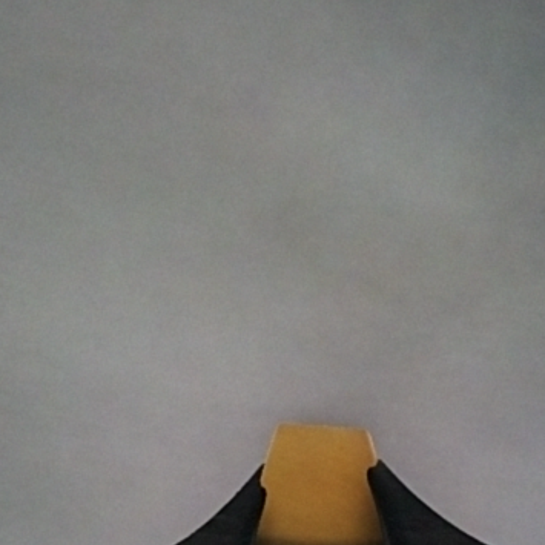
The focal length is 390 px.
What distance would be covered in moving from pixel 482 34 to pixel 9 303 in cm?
25.4

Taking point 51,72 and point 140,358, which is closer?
point 140,358

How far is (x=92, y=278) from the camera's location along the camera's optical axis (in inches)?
7.55

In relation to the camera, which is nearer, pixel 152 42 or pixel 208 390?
pixel 208 390

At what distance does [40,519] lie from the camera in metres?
0.166

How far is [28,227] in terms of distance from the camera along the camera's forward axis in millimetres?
201

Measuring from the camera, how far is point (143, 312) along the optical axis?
0.185 m

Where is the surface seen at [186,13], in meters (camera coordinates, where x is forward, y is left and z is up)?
(0.221, 0.037, 0.116)

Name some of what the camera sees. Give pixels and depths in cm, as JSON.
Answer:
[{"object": "yellow wedge", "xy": [324, 467], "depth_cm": 9.7}]

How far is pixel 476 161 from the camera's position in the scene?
0.613ft

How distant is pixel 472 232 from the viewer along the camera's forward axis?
178mm

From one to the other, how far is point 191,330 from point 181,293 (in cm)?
1.7

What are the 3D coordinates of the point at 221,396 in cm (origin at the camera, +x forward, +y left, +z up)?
(17.1, 2.2, -5.8)

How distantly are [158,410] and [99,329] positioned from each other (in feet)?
0.148

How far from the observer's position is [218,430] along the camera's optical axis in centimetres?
16.7

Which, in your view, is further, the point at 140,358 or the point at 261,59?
the point at 261,59

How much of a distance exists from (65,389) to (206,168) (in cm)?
11.8

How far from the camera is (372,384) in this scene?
164mm
